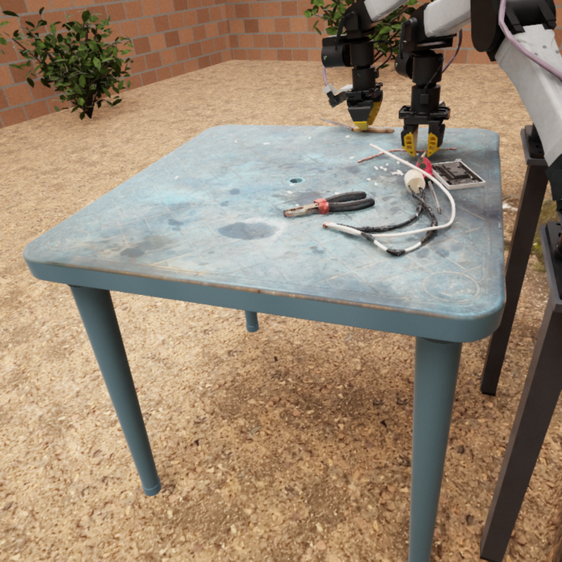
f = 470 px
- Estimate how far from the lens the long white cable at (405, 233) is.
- It's roughly 72.7 cm from the lens.
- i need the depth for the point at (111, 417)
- 147.4 cm or so.
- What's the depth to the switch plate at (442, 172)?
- About 95.4 cm.
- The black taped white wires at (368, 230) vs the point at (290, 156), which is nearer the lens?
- The black taped white wires at (368, 230) is in front.
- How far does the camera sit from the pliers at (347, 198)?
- About 87.4 cm from the camera.
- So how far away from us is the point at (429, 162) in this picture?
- 94.3 cm, roughly.
